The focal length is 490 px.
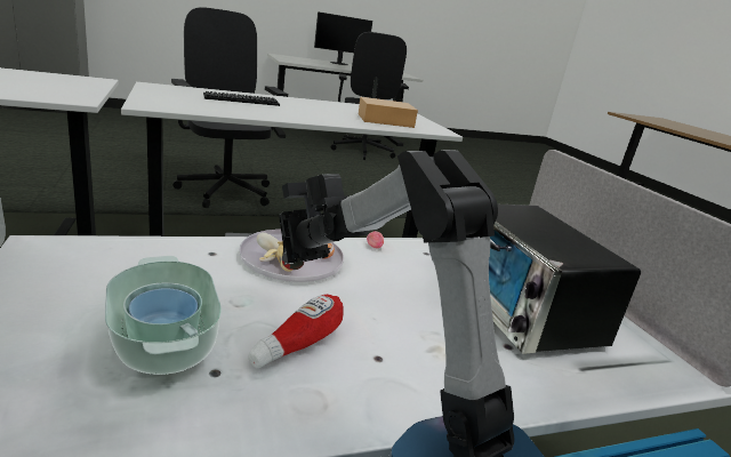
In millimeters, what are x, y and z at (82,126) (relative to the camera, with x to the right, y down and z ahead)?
(-1149, -415, 1973)

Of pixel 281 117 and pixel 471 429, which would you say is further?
pixel 281 117

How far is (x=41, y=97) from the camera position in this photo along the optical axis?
72.71 inches

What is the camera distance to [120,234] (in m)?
2.48

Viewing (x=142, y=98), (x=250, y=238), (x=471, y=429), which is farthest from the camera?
(x=142, y=98)

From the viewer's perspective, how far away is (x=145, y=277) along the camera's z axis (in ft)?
3.14

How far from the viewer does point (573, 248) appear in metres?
1.07

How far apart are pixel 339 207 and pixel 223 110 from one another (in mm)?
1544

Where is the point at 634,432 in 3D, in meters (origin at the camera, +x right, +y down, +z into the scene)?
(0.947, 0.718, 1.709)

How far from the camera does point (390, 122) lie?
2.40m

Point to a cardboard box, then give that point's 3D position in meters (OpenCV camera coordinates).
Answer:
(369, 114), at (0.019, -0.553, 2.363)

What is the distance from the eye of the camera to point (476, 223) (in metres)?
0.61

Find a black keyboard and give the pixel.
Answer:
(258, 98)

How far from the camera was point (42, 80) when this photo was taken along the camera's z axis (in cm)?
213.8

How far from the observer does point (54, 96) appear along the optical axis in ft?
6.22

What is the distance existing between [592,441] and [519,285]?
3.136 ft

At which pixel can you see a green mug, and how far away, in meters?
[174, 330], 0.815 meters

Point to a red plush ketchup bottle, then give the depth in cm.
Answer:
(314,325), 92.2 cm

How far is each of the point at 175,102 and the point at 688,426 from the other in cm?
241.9

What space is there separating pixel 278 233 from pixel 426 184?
33.62 inches

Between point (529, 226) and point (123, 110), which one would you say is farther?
point (123, 110)
